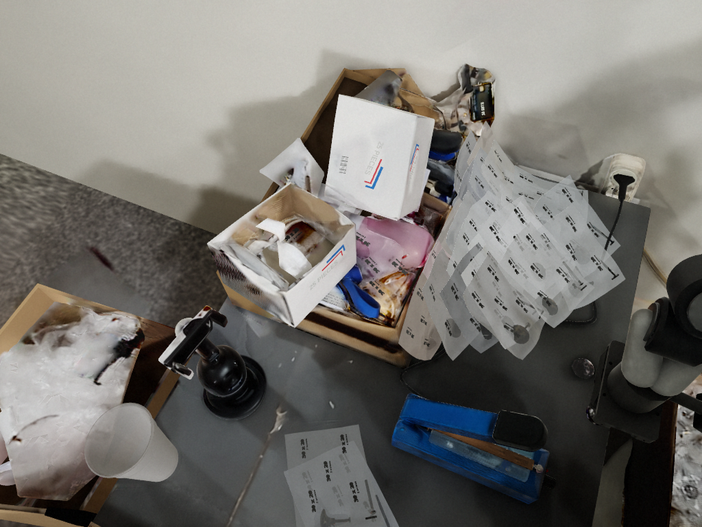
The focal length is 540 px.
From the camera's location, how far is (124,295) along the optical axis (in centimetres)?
174.8

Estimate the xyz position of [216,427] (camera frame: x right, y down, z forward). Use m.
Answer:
(-0.190, 0.232, 0.762)

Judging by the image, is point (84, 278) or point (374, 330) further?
point (84, 278)

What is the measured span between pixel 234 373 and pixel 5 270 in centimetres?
149.6

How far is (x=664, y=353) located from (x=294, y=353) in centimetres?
48.8

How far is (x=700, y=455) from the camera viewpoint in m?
1.154

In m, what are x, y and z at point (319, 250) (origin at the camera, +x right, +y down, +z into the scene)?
(-0.045, -0.019, 0.759)

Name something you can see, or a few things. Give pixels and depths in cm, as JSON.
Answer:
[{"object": "white carton", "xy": [295, 250], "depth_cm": 68.8}, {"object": "black phone holder", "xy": [243, 385], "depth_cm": 74.1}, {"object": "blue bag heat sealer", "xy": [488, 438], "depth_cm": 59.2}]

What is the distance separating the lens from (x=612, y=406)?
0.600m

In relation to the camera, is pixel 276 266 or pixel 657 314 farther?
pixel 276 266

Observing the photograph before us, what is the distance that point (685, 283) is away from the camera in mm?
479

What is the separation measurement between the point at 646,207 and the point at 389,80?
49.0 cm

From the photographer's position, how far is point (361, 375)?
79.2 centimetres

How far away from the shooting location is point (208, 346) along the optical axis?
0.668 meters

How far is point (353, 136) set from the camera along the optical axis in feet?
2.380

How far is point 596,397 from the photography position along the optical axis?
62.3cm

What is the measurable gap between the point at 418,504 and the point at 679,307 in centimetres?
40.7

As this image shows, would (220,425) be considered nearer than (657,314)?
No
